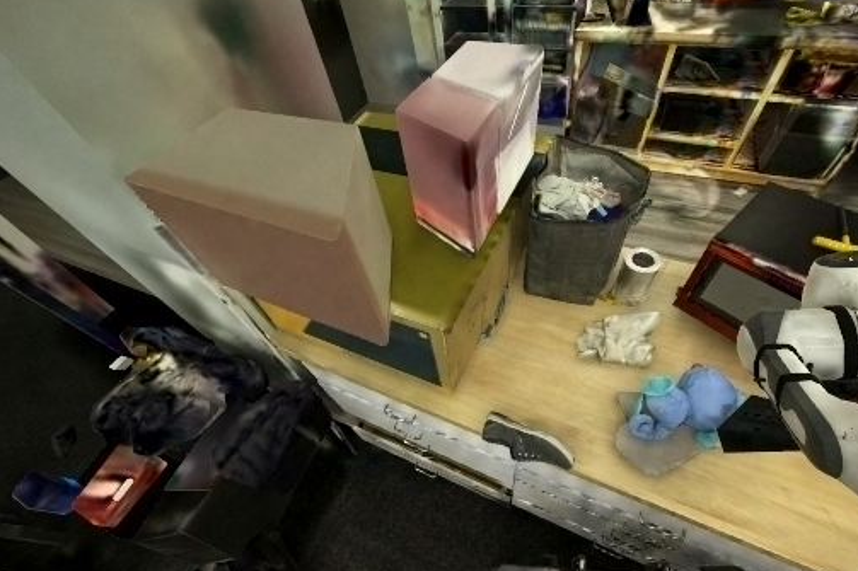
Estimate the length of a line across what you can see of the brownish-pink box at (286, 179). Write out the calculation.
True size ≈ 40.8 cm
Edges: (244, 292), (309, 119)
Size in pixels = √((309 - 244)² + (292 - 119)²) = 185 px
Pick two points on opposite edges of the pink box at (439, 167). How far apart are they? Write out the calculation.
True size ≈ 20.8 cm
Edges: (406, 167), (497, 168)
Size in pixels = √((497 - 406)² + (168 - 167)²) = 91 px
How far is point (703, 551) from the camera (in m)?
0.968
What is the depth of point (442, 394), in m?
1.062
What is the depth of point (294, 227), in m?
0.561
